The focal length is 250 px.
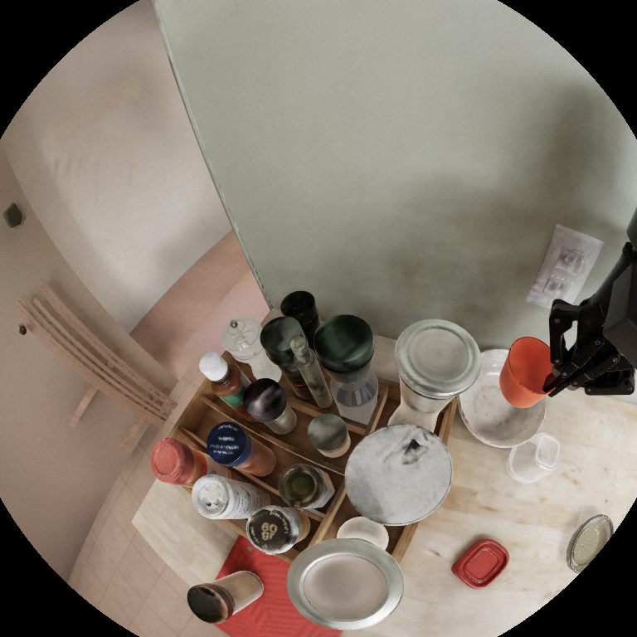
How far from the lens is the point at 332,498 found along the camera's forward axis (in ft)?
0.863

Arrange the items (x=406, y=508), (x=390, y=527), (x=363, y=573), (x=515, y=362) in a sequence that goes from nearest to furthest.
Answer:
(x=363, y=573), (x=406, y=508), (x=390, y=527), (x=515, y=362)

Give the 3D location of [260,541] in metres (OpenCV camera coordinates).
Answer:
(-0.057, 0.220, 0.175)

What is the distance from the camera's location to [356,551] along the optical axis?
0.303 ft

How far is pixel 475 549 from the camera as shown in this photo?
6.64 inches

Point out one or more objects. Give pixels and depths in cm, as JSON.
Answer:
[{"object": "orange-red container", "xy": [522, 365], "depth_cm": 24.1}, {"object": "blue-lidded spice jar", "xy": [232, 441], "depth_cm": 23.3}, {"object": "dark-lidded container", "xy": [271, 406], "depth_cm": 26.9}]

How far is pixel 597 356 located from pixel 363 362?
22.1cm

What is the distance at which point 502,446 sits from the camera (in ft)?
0.716

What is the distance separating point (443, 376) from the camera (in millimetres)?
152

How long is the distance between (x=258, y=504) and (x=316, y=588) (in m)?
0.186

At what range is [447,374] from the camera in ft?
0.499

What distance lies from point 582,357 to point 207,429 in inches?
19.30

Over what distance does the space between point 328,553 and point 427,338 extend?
0.156m

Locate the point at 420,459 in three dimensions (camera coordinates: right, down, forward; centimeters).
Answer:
(7.9, 10.8, 16.2)

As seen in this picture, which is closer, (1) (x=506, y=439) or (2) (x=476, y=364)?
(2) (x=476, y=364)

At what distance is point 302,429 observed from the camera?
335 millimetres

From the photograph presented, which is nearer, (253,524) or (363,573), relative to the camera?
(363,573)

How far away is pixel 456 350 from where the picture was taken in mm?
162
